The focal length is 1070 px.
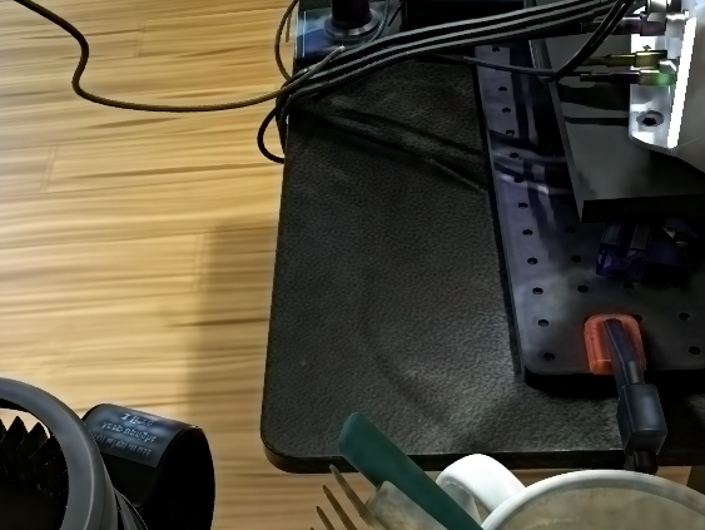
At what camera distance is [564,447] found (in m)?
0.56

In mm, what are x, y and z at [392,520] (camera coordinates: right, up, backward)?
(11, -70, -291)

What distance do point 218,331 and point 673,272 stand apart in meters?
1.17

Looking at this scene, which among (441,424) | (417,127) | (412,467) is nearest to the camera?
(412,467)

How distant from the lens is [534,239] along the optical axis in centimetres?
65.7

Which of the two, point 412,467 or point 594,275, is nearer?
point 412,467

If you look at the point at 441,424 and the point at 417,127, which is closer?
the point at 441,424

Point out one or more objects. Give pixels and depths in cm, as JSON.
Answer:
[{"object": "cord", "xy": [505, 35], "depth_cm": 69.7}]

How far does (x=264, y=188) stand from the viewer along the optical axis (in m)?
1.99

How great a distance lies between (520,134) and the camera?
735mm

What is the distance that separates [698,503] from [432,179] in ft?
1.39

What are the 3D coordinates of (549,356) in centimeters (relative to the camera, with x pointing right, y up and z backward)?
(10.7, -5.0, -59.1)

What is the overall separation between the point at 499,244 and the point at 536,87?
0.504 feet

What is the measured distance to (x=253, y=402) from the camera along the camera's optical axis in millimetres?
1607

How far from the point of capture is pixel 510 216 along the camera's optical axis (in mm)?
675

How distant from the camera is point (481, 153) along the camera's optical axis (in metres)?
0.75

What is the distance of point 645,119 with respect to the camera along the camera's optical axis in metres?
0.67

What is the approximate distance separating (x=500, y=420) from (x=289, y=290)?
160 mm
